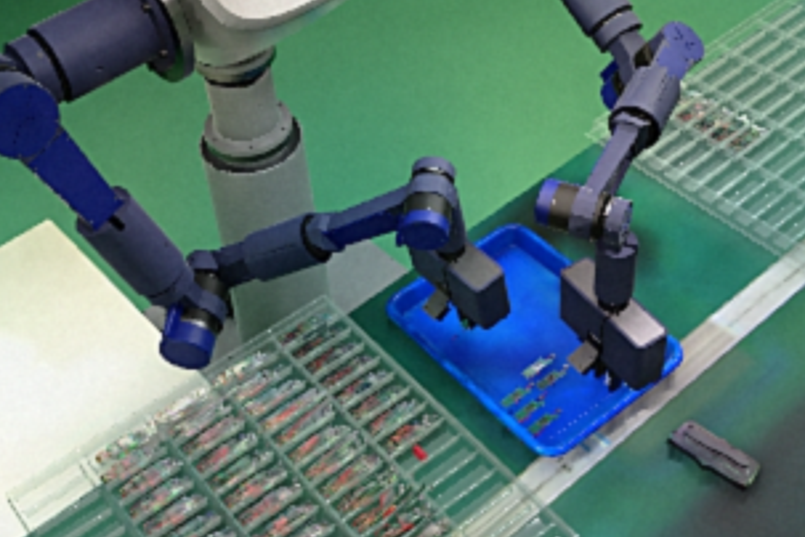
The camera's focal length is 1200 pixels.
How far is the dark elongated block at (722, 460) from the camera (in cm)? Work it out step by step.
Actual size ≈ 10.1 cm
Opposite edges: (675, 430), (751, 478)
Size in pixels = sqrt((751 - 675)^2 + (478 - 430)^2) = 90 px
Depth = focal length * actual size / size in pixels = 1200 * 10.1 / 90 = 134.7 cm
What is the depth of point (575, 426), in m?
1.492
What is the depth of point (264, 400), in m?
1.557
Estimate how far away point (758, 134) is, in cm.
182.3
